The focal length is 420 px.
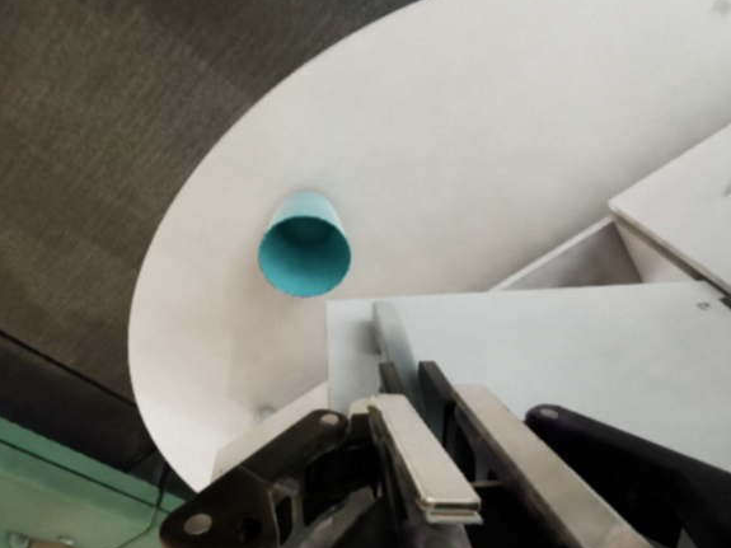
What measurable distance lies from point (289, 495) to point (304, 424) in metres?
0.021

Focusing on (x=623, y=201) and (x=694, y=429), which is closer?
(x=694, y=429)

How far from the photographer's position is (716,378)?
0.696ft

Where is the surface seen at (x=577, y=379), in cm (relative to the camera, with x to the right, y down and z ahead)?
(10.0, 5.3, 20.9)

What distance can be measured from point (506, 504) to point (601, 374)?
5.98 inches

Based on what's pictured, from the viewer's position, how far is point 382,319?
206mm

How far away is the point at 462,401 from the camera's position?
0.371 ft

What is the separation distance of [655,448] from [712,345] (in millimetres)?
167

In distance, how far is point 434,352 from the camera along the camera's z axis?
22.4 cm

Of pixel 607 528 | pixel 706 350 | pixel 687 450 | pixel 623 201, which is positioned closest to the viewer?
pixel 607 528

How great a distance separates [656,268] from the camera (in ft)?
1.167

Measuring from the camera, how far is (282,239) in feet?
1.372

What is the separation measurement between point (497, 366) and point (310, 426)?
0.133 m

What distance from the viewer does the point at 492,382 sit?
0.206m

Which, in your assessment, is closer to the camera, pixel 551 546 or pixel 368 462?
pixel 551 546

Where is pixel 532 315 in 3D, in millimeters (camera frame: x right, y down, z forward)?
(94, 27, 253)

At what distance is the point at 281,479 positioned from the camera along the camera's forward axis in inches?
3.56

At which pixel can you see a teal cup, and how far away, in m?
[309,249], 0.428 m
